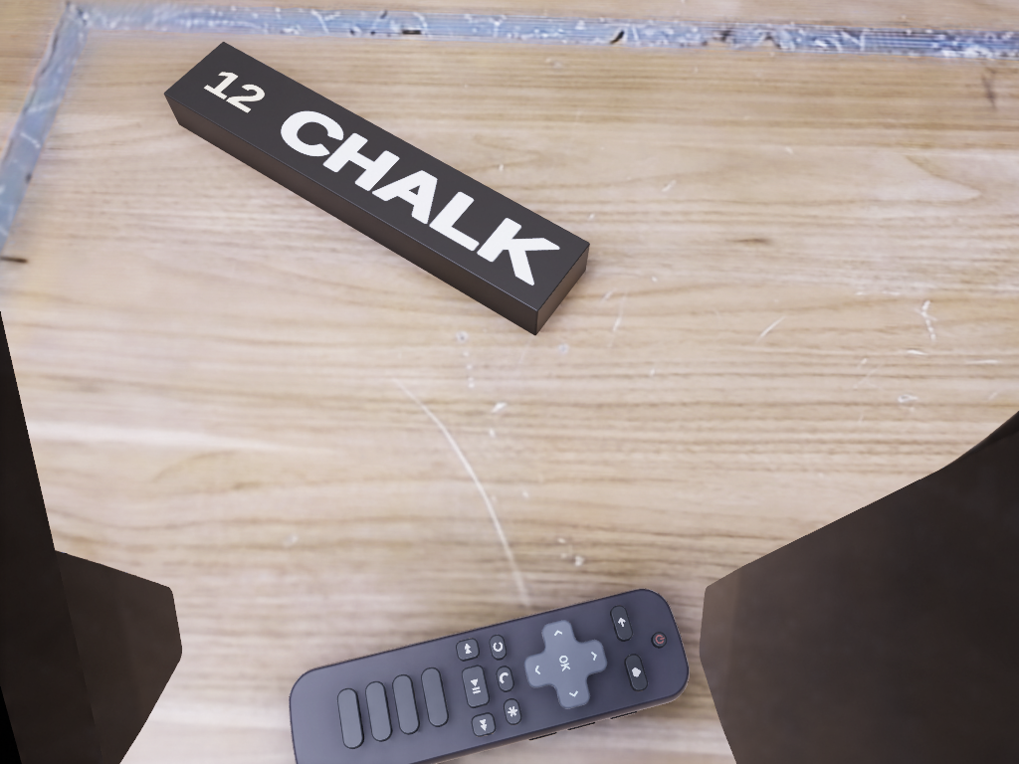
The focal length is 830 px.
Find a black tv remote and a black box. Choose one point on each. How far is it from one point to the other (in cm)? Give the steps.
Black tv remote: pixel (446, 706), depth: about 28.5 cm
Black box: pixel (518, 248), depth: about 36.6 cm
Gap across the image: about 17.2 cm
Depth gap = 36.6 - 28.5 = 8.1 cm
Distance = sqrt(gap across the image^2 + depth gap^2) = sqrt(17.2^2 + 8.1^2) = 19.0 cm
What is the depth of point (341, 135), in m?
0.393
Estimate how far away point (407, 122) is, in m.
0.426
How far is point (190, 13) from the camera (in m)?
0.460
